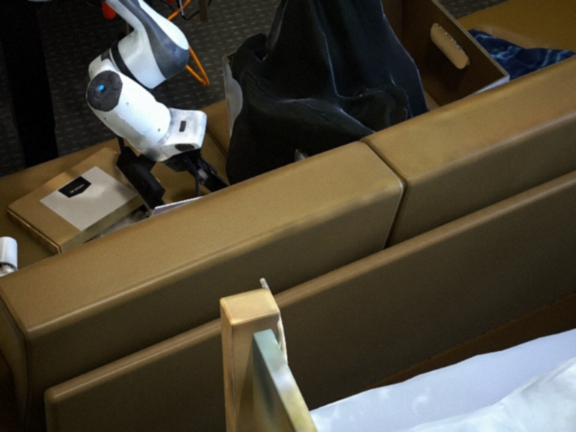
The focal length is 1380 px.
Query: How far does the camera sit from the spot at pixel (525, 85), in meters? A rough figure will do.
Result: 2.2 m
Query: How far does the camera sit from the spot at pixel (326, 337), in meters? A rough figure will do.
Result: 2.2 m
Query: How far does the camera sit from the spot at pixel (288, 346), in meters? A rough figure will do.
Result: 2.1 m
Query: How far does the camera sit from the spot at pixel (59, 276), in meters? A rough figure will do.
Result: 1.9 m
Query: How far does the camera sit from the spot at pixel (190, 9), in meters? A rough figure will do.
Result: 3.7 m
